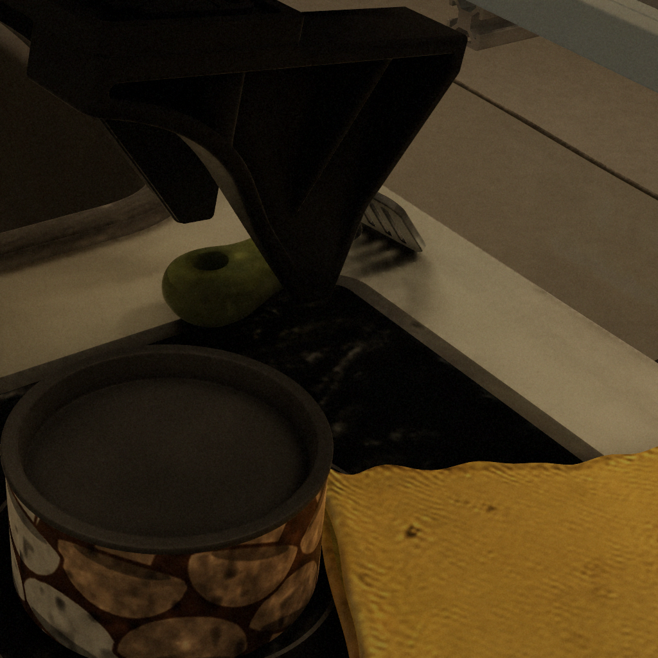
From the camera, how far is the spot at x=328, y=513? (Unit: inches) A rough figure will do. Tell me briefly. It's roughly 11 inches from the lens.
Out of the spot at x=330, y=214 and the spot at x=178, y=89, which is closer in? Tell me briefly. The spot at x=178, y=89 is nearer the lens.
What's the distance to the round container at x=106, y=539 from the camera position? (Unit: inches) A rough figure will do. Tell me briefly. About 9 inches.
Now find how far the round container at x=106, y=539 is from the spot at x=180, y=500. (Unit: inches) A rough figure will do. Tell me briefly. The distance is about 1 inch.
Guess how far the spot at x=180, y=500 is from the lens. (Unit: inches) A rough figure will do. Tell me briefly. Looks like 10 inches.
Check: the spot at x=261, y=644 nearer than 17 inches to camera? Yes.
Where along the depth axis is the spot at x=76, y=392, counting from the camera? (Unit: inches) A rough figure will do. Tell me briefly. The spot at x=76, y=392 sits about 11 inches away.
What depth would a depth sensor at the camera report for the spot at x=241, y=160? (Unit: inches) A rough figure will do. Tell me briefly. About 11 inches from the camera.
